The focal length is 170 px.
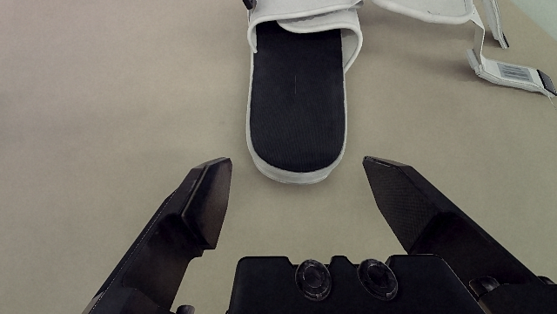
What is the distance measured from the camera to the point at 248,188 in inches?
5.50

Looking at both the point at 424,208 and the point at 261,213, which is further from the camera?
the point at 261,213

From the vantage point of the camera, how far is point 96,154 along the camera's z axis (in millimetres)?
152

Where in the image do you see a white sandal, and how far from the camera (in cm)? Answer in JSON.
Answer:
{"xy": [289, 97], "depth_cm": 13.8}

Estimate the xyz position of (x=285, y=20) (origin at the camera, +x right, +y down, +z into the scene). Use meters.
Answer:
(0.007, -0.121, 0.148)

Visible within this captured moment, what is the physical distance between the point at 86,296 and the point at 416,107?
310 millimetres

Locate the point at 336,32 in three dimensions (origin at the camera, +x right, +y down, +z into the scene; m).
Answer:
(0.057, -0.122, 0.163)

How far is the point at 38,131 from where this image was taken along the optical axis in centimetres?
16.2

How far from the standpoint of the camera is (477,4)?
210 millimetres

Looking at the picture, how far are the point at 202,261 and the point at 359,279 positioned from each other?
133 millimetres

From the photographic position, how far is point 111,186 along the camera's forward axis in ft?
0.468

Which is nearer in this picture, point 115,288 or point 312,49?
point 115,288

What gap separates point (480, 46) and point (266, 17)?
0.598 feet

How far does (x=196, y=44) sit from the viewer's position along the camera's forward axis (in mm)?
196

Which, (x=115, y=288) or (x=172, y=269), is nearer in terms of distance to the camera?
(x=115, y=288)

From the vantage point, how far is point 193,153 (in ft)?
0.495

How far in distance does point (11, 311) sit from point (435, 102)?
0.379 metres

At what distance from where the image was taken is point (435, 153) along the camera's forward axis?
14.7 centimetres
